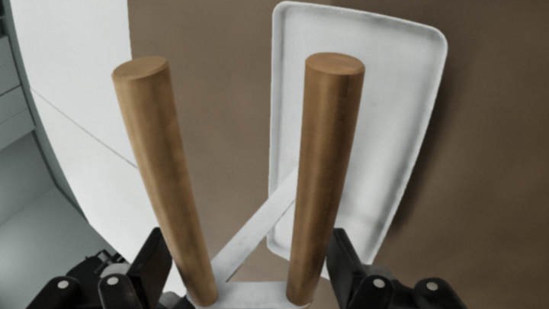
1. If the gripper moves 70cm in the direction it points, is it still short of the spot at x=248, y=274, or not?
Nope
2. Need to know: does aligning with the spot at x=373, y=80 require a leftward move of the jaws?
Nope
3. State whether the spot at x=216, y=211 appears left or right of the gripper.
left
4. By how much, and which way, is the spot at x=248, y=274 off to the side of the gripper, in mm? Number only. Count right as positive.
-10
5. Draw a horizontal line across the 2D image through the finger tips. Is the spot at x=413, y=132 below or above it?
Above
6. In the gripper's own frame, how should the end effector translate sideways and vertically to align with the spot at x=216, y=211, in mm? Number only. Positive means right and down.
[-60, 132]
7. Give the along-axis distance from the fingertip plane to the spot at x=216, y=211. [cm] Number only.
28.7
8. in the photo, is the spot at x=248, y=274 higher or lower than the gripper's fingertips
Lower
